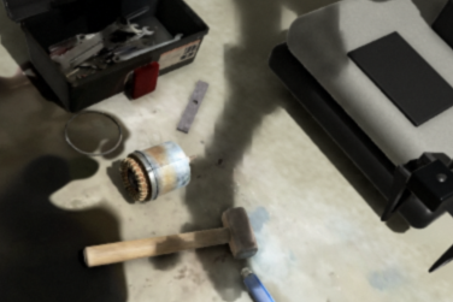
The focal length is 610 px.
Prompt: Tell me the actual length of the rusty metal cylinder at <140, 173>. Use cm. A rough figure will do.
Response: roughly 14 cm

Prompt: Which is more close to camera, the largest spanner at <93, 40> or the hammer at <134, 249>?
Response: the hammer

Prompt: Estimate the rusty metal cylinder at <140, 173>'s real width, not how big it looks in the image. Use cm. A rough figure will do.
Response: roughly 9 cm

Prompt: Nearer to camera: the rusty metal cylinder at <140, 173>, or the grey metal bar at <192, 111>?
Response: the rusty metal cylinder

